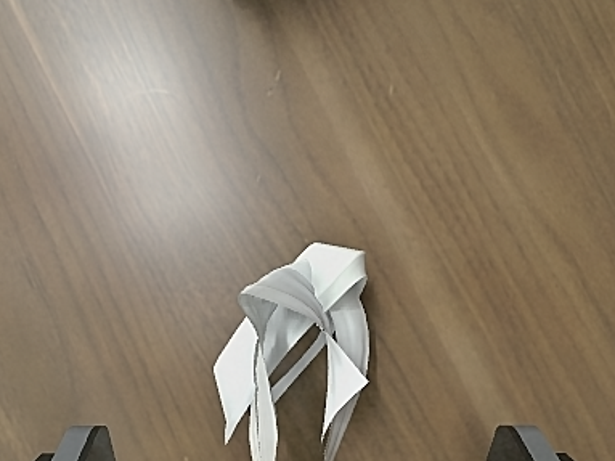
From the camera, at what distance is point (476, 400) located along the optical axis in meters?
0.21

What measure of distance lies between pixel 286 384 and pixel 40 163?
0.15 metres

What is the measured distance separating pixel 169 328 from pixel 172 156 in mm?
78

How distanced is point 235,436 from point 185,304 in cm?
6.4

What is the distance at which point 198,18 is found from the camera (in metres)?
0.21

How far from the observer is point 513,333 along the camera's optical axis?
0.21 meters

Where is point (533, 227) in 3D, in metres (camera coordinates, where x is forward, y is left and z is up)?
(0.219, -0.102, 0.000)

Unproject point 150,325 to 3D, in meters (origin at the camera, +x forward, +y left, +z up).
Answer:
(0.203, 0.073, -0.044)

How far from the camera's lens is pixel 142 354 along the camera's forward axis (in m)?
0.20

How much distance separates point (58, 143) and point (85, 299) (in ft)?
0.24

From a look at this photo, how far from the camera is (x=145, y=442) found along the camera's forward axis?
0.20 meters

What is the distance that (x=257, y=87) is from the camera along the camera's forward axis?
21.4cm

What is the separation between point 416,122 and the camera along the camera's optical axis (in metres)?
0.22

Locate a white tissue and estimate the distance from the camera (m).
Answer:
[315, 272], 0.176 m

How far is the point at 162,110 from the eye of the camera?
21.0cm
